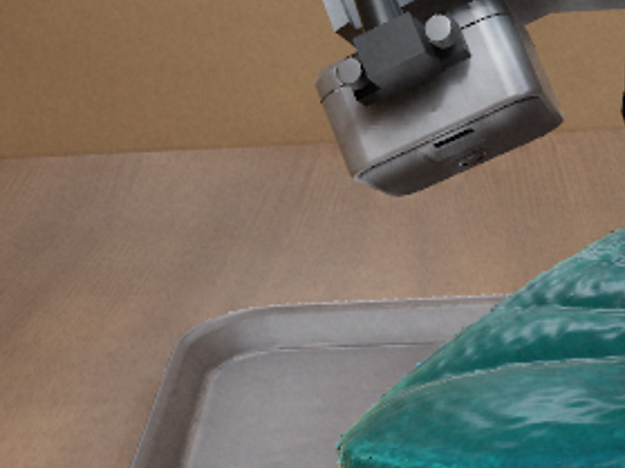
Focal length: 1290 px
**Next, the distance between point <467, 186> and point <532, 419>. Use millimetres. Answer in a sentence.**
distance from point <467, 186> to point <532, 419> is roughly 717 mm

**Give me the depth of point <106, 319>. Use millimetres. Answer in a sentence.**
The camera sees point <106, 319> at a depth of 666 mm.

**What is the depth value of point <108, 457>? Use millimetres. Answer in a sentence.**
The depth of point <108, 457> is 520 mm.

**Checking: how far is point <164, 392> from my camera right now? Use millimetres. Answer in a sentence.**
Along the camera's viewing axis, point <164, 392> is 533 mm out.

**What depth would a depth sensor at the camera report for point <467, 186>? Use millimetres. Answer in a sentence.**
Point <467, 186> lies at roughly 852 mm from the camera.

**Can you tell me which is farther away, point <532, 419> or point <420, 5>? Answer in a sentence.**
Of point <532, 419> and point <420, 5>, the more distant from the viewpoint is point <420, 5>.

**Guess how far point <234, 354> is from the lens. Use millimetres. Answer in a sentence.**
Point <234, 354> sits 601 mm from the camera.

**Not the pixel distance, the real one: how far is point <164, 392> from point <106, 319>? Use millimetres. Answer in a sentence.**
From point <164, 392> to point <106, 319> it is 142 mm.

